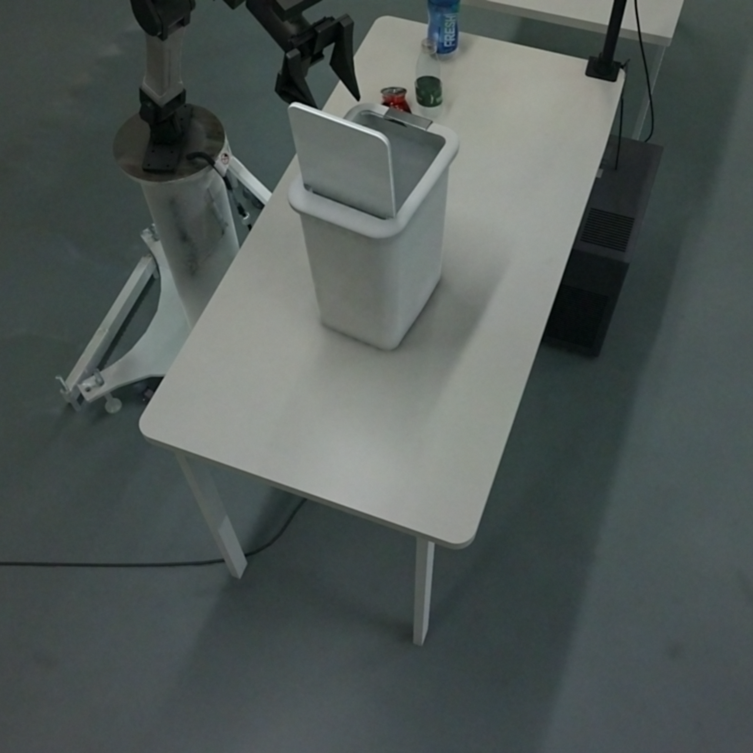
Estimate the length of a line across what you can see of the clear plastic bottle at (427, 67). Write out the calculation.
Physical span ≈ 17.5 cm
Opposite edges: (426, 38), (430, 118)
Span in pixels = √((430 - 426)² + (118 - 38)²) = 80 px
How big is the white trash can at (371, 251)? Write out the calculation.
Physical span ≈ 40.9 cm
Opposite edges: (371, 344), (373, 103)
Span in pixels = √((373 - 371)² + (344 - 103)²) = 241 px
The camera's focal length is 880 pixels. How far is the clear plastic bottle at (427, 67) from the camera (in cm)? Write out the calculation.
Depth = focal length × physical span / span in pixels = 880 × 17.5 / 80 = 192.5 cm
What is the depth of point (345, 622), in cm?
207.8
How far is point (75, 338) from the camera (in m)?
2.540
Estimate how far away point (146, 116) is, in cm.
178.2
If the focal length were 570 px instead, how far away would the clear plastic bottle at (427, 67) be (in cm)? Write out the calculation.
Depth = focal length × physical span / span in pixels = 570 × 17.5 / 80 = 124.7 cm
